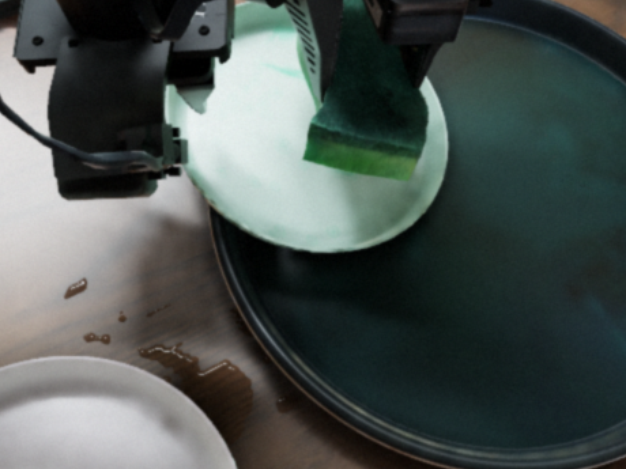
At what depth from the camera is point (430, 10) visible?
0.40m

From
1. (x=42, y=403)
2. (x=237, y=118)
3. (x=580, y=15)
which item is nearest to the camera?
(x=42, y=403)

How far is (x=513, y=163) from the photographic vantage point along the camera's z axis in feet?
1.99

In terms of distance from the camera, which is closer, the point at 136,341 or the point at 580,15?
the point at 136,341

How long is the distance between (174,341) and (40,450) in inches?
3.54

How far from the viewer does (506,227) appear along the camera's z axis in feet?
1.91

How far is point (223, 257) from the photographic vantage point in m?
0.53

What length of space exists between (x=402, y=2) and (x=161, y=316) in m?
0.24

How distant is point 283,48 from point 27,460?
29.7cm

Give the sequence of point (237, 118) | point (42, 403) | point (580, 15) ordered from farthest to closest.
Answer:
point (580, 15)
point (237, 118)
point (42, 403)

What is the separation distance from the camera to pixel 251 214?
21.57 inches

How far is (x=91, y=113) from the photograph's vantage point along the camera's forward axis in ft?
1.39

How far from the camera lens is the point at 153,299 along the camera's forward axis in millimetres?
540

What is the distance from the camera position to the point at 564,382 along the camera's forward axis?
537mm

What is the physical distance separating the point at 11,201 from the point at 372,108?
228 mm

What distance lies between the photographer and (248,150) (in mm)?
564

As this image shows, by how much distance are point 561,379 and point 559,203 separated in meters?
0.13

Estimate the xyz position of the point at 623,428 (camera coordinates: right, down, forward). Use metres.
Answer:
(0.185, 0.116, 0.523)

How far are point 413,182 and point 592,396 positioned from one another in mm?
177

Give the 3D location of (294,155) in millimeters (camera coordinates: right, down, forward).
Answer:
(-11, -51, 572)

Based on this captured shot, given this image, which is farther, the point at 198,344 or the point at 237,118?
the point at 237,118

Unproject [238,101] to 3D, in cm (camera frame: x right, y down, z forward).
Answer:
(-4.7, -8.6, 57.7)
